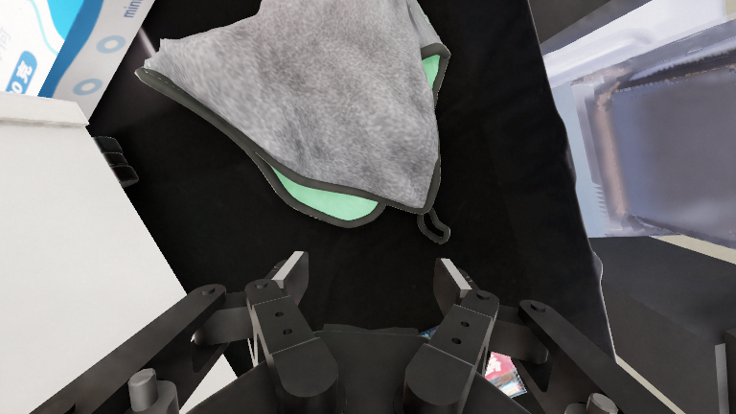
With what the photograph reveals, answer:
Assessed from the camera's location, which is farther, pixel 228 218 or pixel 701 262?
pixel 701 262

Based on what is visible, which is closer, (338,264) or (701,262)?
(338,264)

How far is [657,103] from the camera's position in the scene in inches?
11.02

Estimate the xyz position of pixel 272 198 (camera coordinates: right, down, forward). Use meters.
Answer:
(-0.088, -0.008, 0.237)

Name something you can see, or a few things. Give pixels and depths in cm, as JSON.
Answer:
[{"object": "gray towel", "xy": [290, 78], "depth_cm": 19.6}]

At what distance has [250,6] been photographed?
0.20 metres

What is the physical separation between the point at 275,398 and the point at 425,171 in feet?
0.60

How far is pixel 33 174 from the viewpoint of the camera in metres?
0.14

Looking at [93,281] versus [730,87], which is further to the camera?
[730,87]

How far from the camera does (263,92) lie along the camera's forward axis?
0.606ft

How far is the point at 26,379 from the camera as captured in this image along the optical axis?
4.46 inches

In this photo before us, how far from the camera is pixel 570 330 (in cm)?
8.5

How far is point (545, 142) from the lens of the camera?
22.1 cm

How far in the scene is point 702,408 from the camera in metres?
0.30

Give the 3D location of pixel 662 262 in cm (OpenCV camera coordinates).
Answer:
(44.5, 8.3, 38.7)

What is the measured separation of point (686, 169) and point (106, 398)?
0.47 m

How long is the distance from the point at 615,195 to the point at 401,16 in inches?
16.09

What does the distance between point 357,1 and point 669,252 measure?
0.57 m
